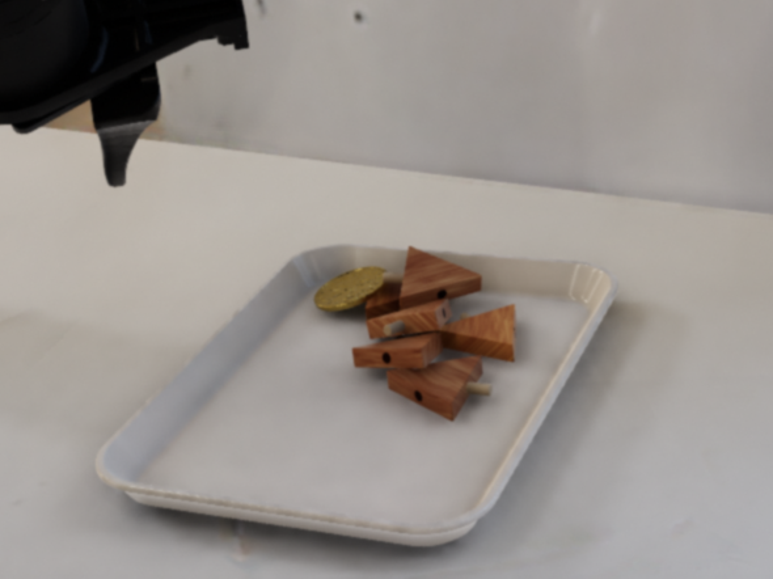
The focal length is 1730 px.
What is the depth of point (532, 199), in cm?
97.1
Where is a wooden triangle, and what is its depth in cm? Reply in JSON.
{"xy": [388, 356], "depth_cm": 78.2}
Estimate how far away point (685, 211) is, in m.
0.93
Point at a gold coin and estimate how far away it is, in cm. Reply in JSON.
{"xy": [357, 283], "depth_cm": 86.5}
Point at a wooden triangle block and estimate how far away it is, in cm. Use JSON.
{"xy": [478, 328], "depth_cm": 80.5}
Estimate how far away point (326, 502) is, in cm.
70.0
